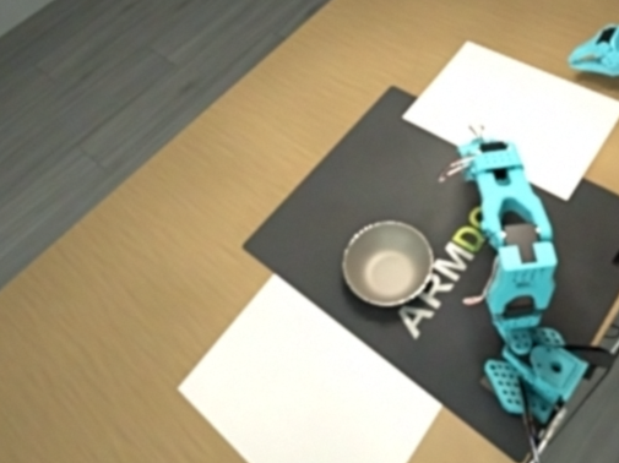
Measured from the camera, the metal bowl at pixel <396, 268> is 0.8 meters away.
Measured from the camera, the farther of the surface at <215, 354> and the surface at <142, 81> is the surface at <142, 81>.
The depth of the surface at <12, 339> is 0.9 meters.
